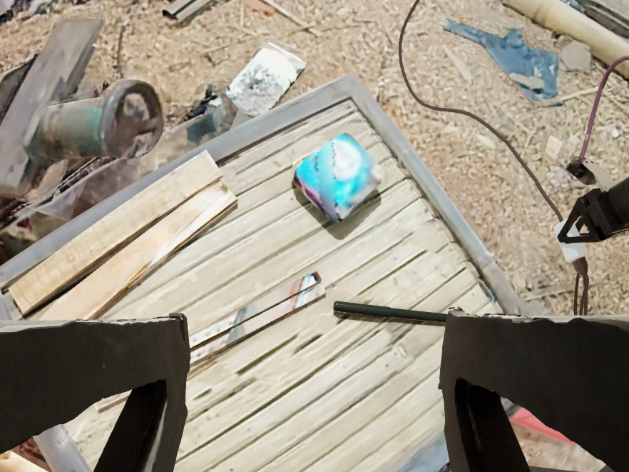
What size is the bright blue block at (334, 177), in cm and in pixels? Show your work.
Physical size ≈ 6.3 cm
Edges: (309, 200), (365, 149)
Size in pixels = √((365 - 309)² + (200 - 149)²) = 76 px
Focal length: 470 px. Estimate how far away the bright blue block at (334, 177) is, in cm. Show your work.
Distance from the camera = focal length · physical size / size in pixels = 470 · 6.3 / 76 = 39.0 cm
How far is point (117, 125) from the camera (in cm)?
43.8
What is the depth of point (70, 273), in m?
0.33
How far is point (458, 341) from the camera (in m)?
0.07
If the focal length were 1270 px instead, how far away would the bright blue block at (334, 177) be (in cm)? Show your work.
Distance from the camera = focal length · physical size / size in pixels = 1270 · 6.3 / 76 = 105.3 cm
